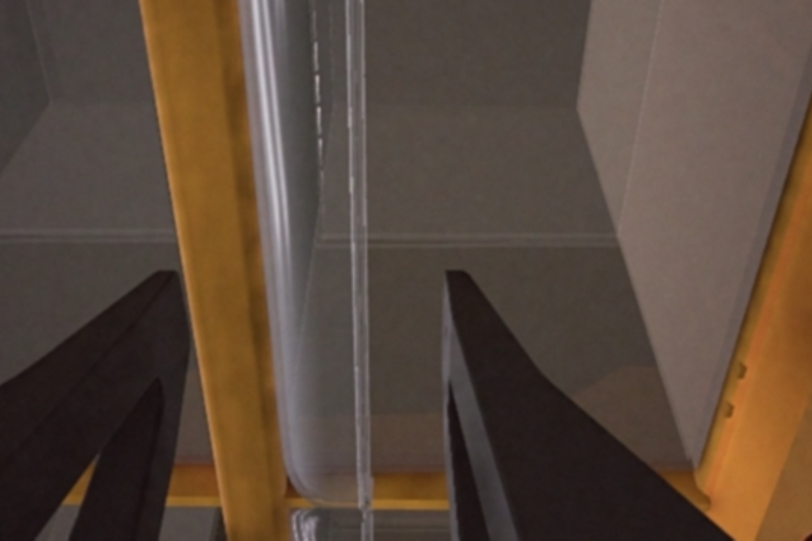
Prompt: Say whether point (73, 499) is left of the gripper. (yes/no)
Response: yes

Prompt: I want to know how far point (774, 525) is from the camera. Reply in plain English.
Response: From the look of it, point (774, 525) is 16.2 cm from the camera.

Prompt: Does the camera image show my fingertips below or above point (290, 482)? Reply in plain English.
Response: The fingertips appear above point (290, 482) in the camera image.

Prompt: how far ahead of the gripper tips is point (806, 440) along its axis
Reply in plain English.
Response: Ignoring sideways offset, point (806, 440) is ahead of the fingertips along the gripper's axis by 0.5 cm.

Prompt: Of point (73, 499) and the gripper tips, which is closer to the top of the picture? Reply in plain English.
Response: The gripper tips are nearer the top of the picture than point (73, 499).

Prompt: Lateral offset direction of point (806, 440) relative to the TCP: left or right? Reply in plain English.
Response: To bring the tool in line with point (806, 440), nudge it right.

